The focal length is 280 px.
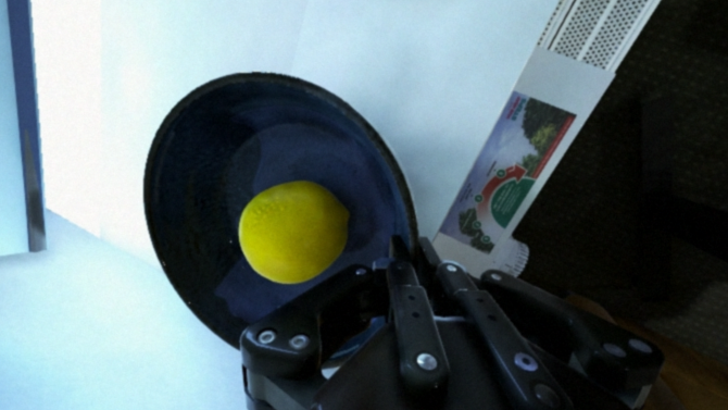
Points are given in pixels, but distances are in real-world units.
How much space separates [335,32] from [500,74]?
0.12m

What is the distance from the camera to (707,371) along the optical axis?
28.95 inches

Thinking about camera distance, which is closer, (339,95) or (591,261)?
(339,95)

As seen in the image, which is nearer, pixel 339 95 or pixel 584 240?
pixel 339 95

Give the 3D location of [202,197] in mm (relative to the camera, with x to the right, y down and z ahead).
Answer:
(-121, -5, 211)

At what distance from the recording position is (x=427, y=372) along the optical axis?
2.60 inches

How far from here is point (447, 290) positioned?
0.364ft

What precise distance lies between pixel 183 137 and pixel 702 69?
117.4cm

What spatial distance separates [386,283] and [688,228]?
0.90 metres

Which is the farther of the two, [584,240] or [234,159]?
[584,240]

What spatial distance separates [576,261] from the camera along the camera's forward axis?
915 millimetres

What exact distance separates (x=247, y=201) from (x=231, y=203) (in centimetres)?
1.3

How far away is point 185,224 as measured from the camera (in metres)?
0.21

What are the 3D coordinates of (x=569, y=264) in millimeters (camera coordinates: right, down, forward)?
(705, 206, 924)

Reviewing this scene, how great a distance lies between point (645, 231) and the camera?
77.0cm

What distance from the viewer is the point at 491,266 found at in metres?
0.39

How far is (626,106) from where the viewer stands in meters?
0.77

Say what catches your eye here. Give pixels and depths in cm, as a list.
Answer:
- yellow lemon (275, 236): 15.7 cm
